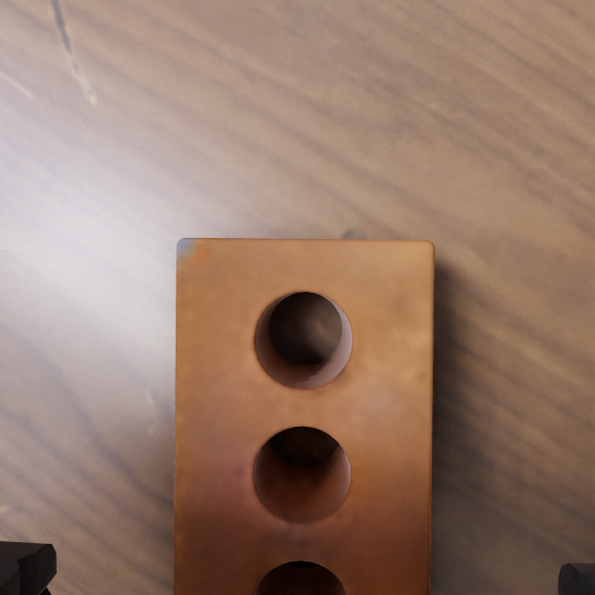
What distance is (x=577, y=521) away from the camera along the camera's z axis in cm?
15.1

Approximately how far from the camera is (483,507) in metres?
0.15

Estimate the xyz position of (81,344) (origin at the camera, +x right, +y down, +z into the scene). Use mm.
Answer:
(-61, 13, 154)

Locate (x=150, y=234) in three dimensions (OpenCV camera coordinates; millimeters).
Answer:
(-42, -18, 153)

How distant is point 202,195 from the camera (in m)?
0.15

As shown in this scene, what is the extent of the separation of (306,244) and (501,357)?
72 mm

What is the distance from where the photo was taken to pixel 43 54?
0.504 feet

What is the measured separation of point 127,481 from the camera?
0.15 meters

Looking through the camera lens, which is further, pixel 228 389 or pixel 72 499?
pixel 72 499

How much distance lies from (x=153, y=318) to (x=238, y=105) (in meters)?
0.06

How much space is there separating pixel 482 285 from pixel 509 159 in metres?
0.04

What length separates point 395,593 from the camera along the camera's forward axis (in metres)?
0.11

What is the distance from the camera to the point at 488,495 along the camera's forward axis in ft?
0.50

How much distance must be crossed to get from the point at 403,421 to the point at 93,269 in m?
0.10

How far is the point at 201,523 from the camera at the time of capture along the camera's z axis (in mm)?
115

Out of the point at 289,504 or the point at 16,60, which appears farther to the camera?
the point at 16,60

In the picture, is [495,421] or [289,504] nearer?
[289,504]
